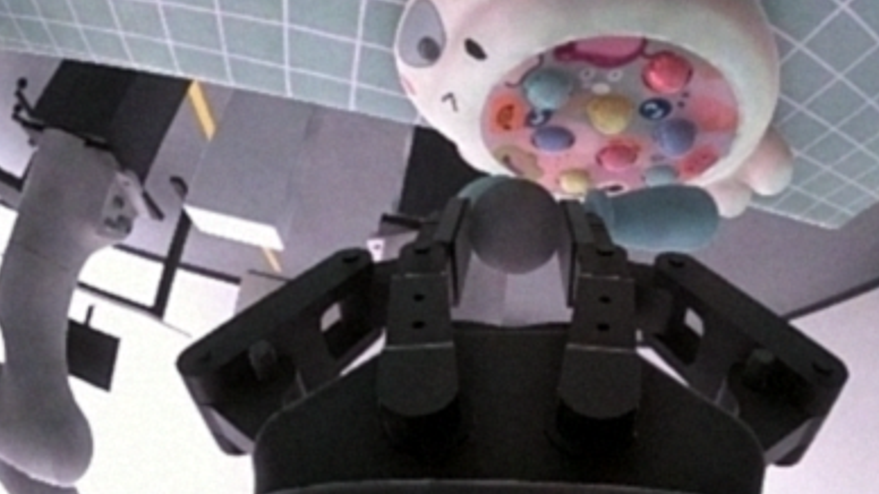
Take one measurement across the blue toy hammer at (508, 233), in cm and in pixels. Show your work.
True size ~ 3.3 cm
Edges: (508, 174), (508, 273)
Size in pixels = 273 - 174 = 99 px
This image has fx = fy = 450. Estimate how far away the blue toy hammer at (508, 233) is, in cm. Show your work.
Distance from the camera = focal length * true size / size in pixels = 450 * 3.3 / 99 = 15.0 cm
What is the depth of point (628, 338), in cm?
7.3
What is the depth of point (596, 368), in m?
0.06
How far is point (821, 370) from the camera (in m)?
0.07
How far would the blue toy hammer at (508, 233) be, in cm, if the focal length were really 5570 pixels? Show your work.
Distance from the camera = focal length * true size / size in pixels = 5570 * 3.3 / 99 = 185.7 cm
